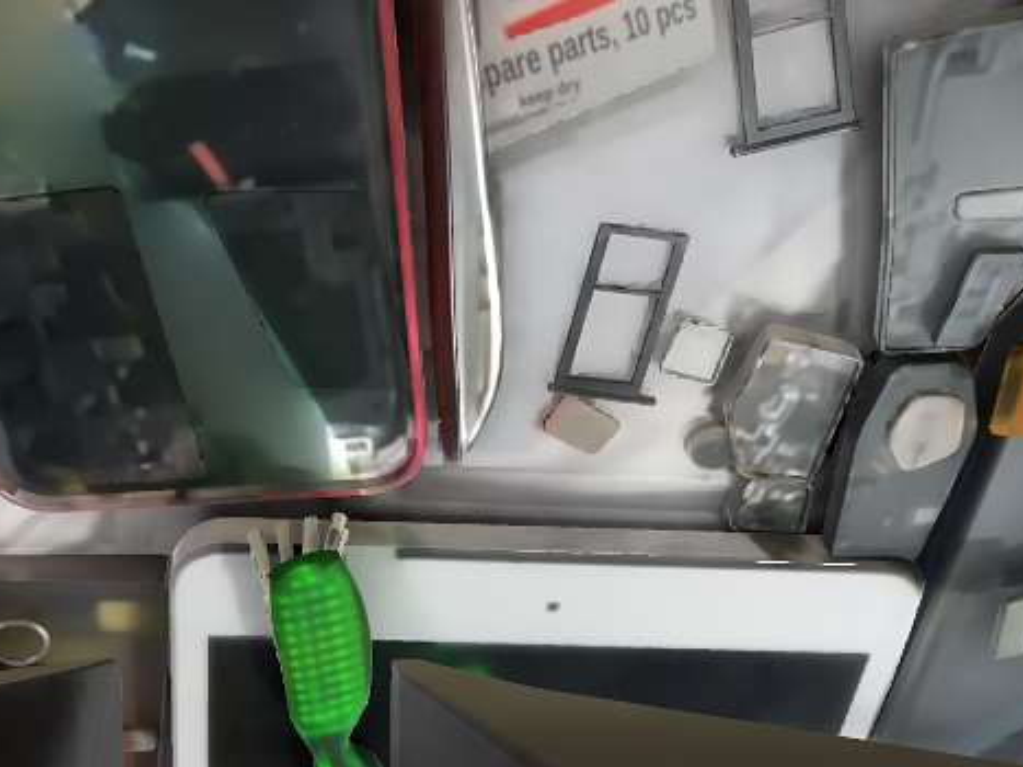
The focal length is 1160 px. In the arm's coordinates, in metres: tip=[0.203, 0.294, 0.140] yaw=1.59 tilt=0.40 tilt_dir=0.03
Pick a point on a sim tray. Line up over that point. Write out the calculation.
Sim tray: at (840, 51)
Spot straight below the gripper: (295, 252)
Offset right in the image: about 0.079 m
Offset up in the image: about 0.030 m
Image right, in the arm's axes = (cos(yaw), sin(yaw)) = (cos(1.59), sin(1.59)) = (-0.019, 1.000)
Image up, in the arm's axes = (-sin(yaw), cos(yaw)) = (-1.000, -0.019)
Move = offset right * image right + offset up * image up = 0.079 * (-0.019, 1.000) + 0.030 * (-1.000, -0.019) = (-0.032, 0.078) m
Goal = tip + move = (0.203, 0.294) + (-0.032, 0.078) = (0.171, 0.372) m
Length of the move = sqrt((-0.032)^2 + 0.078^2) = 0.084 m
Lined up before the move (within 0.02 m)? 0.084 >= 0.02, so no
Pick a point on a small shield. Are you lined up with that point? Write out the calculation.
Small shield: at (704, 353)
Spot straight below the gripper: (295, 252)
Offset right in the image: about 0.069 m
Offset up in the image: about -0.022 m
Image right, in the arm's axes = (cos(yaw), sin(yaw)) = (cos(1.59), sin(1.59)) = (-0.019, 1.000)
Image up, in the arm's axes = (-sin(yaw), cos(yaw)) = (-1.000, -0.019)
Move = offset right * image right + offset up * image up = 0.069 * (-0.019, 1.000) + (-0.022) * (-1.000, -0.019) = (0.021, 0.069) m
Goal = tip + move = (0.203, 0.294) + (0.021, 0.069) = (0.224, 0.363) m
Length of the move = sqrt(0.021^2 + 0.069^2) = 0.072 m
Lined up (within 0.02 m)? 0.072 >= 0.02, so no
